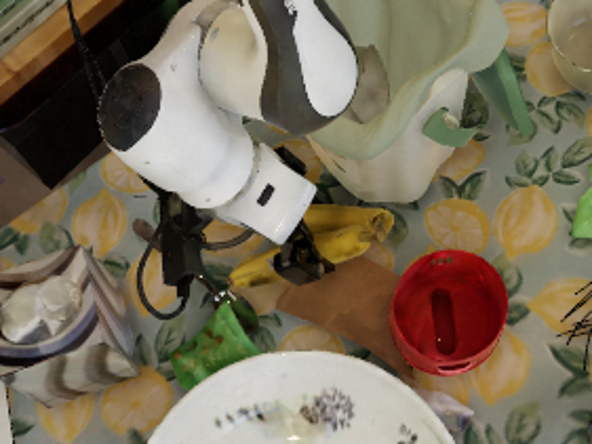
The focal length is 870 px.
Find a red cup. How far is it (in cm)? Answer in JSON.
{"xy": [432, 325], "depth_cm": 92.0}
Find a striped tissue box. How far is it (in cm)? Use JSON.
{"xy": [41, 344], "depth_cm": 84.9}
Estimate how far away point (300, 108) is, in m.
0.693
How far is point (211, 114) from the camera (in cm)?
73.7
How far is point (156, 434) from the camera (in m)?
0.853
